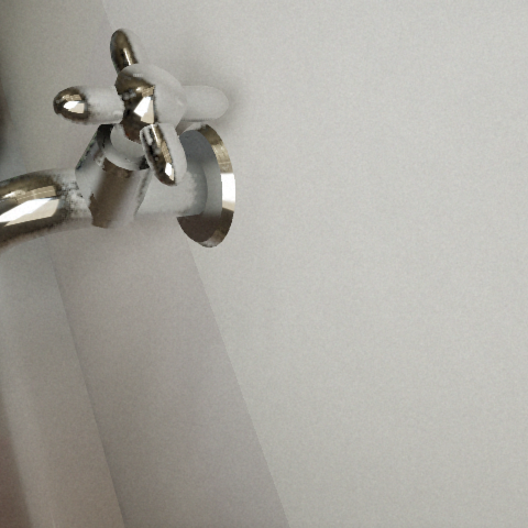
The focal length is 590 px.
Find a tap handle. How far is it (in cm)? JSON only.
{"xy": [152, 133], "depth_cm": 15.4}
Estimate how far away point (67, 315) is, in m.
0.414
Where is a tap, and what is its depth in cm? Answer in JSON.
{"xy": [120, 184], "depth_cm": 17.8}
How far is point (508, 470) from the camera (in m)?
0.127
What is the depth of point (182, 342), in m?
0.259
